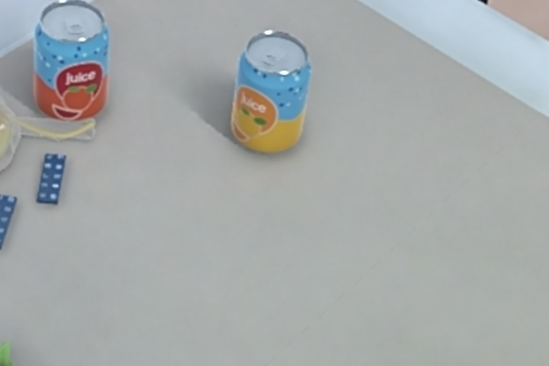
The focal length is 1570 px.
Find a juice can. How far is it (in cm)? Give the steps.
Position in the image: (82, 31)
Opposite edges: (72, 0), (72, 120)
Size in pixels = 120 - 0 = 120 px
Actual size: about 10.2 cm
Depth = focal length * actual size / size in pixels = 1570 * 10.2 / 120 = 133.4 cm
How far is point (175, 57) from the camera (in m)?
1.414
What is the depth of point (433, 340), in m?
1.230
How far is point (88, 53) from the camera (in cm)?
128.2
